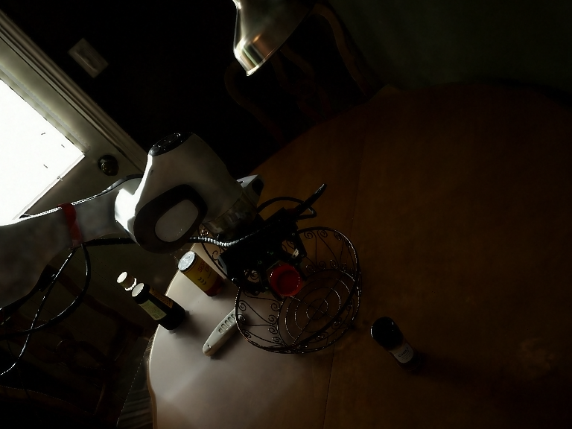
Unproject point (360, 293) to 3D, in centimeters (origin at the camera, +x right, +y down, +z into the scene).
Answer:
(15.7, 16.4, 116.3)

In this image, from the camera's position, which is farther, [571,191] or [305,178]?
[305,178]

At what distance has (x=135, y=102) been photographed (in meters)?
2.015

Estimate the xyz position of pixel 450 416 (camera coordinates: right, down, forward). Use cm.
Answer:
(27.8, 34.0, 93.5)

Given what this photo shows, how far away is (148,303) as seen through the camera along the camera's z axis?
1.418m

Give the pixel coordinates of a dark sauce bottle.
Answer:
[173, 316]

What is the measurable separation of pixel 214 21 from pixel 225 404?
1.379 meters

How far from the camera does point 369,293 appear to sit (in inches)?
47.34

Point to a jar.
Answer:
[409,361]

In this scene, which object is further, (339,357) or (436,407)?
(339,357)

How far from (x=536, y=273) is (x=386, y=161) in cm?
53.7

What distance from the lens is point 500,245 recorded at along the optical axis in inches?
43.10

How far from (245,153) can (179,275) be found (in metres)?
0.799

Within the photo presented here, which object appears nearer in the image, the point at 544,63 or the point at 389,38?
the point at 544,63

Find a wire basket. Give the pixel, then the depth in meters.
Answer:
(279, 348), 1.083 meters

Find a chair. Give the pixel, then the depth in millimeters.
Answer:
(141, 407), 1811 millimeters

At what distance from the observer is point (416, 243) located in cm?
121.6

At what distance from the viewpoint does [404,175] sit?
137.7cm

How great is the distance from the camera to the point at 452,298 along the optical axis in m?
1.079

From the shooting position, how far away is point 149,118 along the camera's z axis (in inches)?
81.18

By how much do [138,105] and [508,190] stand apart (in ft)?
4.475
